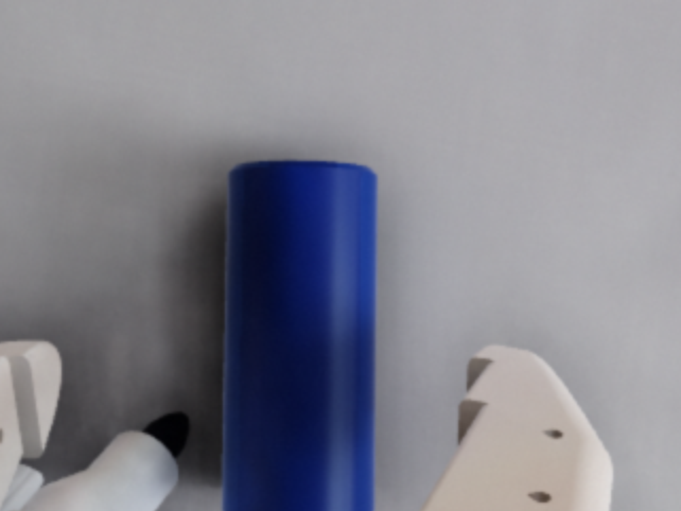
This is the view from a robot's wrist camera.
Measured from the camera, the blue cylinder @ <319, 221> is 4.4 inches away.
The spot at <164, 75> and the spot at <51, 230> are 0.9 inches apart.
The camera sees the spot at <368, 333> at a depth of 4.5 inches.
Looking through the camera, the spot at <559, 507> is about 3.1 inches away.
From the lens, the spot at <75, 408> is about 5.0 inches away.
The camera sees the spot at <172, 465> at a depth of 4.7 inches.
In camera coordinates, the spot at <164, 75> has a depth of 5.1 inches.
